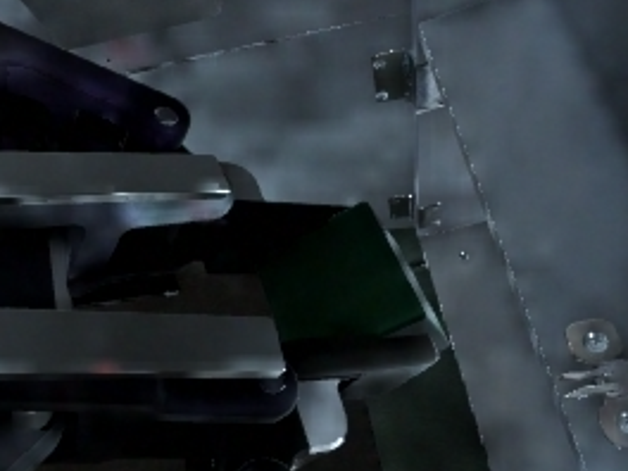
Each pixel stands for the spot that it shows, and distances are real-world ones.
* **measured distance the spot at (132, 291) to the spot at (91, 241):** 3cm
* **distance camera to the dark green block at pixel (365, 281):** 12cm
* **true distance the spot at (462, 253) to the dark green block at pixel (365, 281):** 44cm
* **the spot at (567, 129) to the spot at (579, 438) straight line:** 12cm
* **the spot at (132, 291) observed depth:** 12cm
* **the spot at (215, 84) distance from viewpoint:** 34cm
